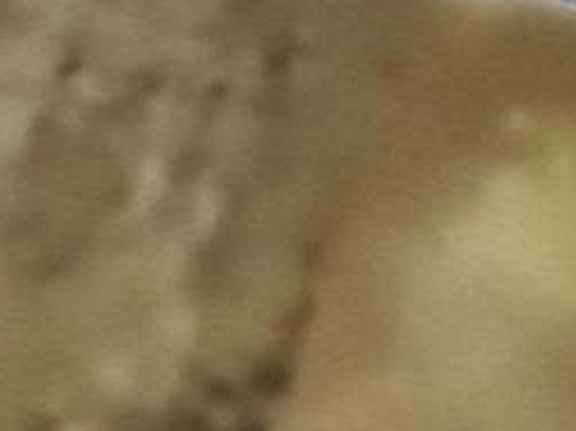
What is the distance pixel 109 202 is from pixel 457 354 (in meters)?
0.17

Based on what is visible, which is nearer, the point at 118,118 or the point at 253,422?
the point at 253,422

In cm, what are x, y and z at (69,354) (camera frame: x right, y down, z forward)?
(-9.8, 6.3, 72.8)

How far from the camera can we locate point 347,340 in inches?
28.88

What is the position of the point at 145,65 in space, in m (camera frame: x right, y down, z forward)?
(-0.069, -0.073, 0.786)

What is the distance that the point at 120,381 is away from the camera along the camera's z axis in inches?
28.47

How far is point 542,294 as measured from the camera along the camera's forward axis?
0.74m

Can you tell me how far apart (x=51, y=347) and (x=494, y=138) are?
22.9 cm

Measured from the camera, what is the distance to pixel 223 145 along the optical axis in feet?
2.53

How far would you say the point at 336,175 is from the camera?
0.77 metres

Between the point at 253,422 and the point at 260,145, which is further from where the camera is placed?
the point at 260,145

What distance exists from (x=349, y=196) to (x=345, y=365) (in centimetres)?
8.3

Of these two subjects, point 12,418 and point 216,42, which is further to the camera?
point 216,42

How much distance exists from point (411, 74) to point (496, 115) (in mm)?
45

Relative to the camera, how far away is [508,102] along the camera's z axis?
782 millimetres

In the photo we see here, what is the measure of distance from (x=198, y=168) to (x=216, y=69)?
0.174 ft

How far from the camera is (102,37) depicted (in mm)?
791

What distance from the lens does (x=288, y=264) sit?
2.451 ft

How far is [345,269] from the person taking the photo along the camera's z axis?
747mm

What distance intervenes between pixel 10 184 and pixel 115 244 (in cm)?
5.9

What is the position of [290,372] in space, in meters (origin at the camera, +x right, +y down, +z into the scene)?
(0.001, 0.070, 0.727)
